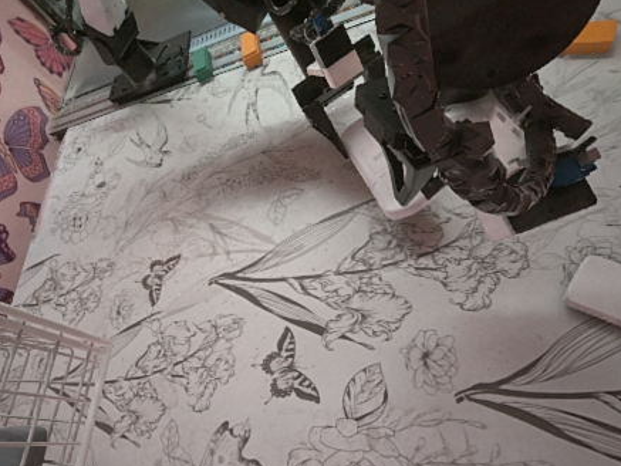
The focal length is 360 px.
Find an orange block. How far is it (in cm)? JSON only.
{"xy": [249, 44], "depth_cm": 63.7}
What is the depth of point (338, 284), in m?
0.441
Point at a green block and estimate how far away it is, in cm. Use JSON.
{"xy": [202, 58], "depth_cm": 68.0}
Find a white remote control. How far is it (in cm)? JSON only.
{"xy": [593, 294], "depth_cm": 32.3}
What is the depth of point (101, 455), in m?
0.495
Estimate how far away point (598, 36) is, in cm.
40.3
